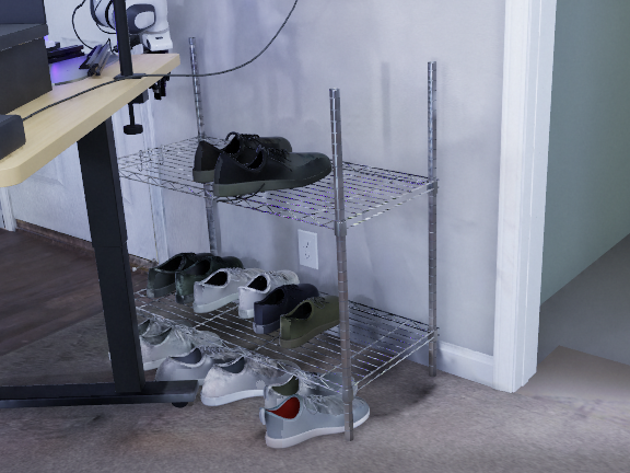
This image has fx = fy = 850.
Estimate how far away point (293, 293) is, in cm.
244.6
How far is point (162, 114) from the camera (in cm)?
286.8
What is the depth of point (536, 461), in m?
2.045
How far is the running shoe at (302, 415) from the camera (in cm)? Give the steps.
Real size ≈ 11.5 cm
Opposite edges: (296, 394), (309, 438)
Apparent size = √((309 − 296)² + (438 − 394)²) = 46 px
Depth = focal length × real size / apparent size = 850 × 11.5 / 46 = 212.5 cm
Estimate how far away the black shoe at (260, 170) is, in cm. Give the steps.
Real size ≈ 30.1 cm
Opposite edges: (214, 179), (328, 157)
Apparent size = √((328 − 214)² + (179 − 157)²) = 116 px
Depth = focal length × real size / apparent size = 850 × 30.1 / 116 = 220.6 cm
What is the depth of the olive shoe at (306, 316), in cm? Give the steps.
Real size ≈ 10.0 cm
Opposite edges: (299, 304), (317, 334)
Apparent size = √((317 − 299)² + (334 − 304)²) = 35 px
Depth = focal length × real size / apparent size = 850 × 10.0 / 35 = 242.9 cm
